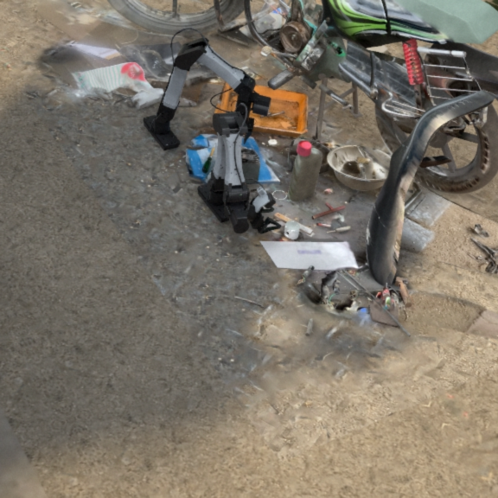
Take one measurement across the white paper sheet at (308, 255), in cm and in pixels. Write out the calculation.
True span ≈ 31.5 cm
Opposite edges: (268, 255), (354, 256)
Span in the image = √((354 - 268)² + (256 - 255)²) = 86 px
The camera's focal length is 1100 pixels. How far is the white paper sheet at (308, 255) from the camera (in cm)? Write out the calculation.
Distance from the camera = focal length × true span / span in the image = 1100 × 31.5 / 86 = 402.9 cm
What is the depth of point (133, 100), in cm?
450.1
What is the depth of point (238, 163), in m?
3.80
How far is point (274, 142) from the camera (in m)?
4.45
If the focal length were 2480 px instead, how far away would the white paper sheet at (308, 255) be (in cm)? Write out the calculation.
Distance from the camera = focal length × true span / span in the image = 2480 × 31.5 / 86 = 908.4 cm
